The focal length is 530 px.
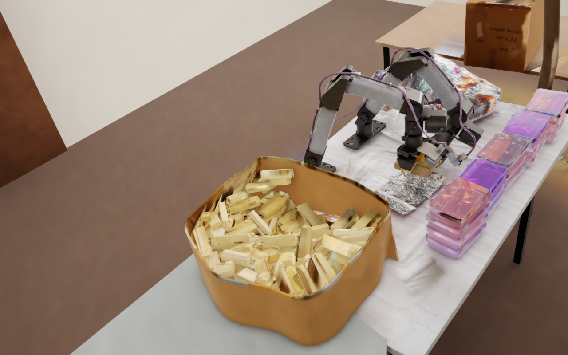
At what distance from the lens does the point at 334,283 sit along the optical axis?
4.263ft

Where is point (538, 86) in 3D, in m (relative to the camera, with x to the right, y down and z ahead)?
(1.023, -0.367, 2.124)

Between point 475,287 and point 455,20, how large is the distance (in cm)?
150.1

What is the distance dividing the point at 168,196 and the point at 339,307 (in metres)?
1.983

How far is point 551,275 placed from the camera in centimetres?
230.1

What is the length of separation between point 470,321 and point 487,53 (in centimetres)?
120.1

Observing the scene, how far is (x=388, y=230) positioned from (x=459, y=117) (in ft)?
1.697

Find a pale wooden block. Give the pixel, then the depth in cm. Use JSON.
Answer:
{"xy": [233, 238], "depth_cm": 152.6}

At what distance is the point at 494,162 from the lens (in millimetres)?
1676

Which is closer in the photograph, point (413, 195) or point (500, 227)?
point (500, 227)

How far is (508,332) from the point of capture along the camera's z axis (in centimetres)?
211.6

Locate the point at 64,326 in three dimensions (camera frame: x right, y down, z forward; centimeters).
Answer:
(-103.0, 70.0, 247.3)

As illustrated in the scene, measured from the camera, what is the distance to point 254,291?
4.420ft

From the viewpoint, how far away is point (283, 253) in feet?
4.760

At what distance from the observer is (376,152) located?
2014 millimetres

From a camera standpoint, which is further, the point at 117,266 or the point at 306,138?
the point at 306,138

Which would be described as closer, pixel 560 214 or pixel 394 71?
pixel 394 71

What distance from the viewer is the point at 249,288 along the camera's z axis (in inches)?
53.00
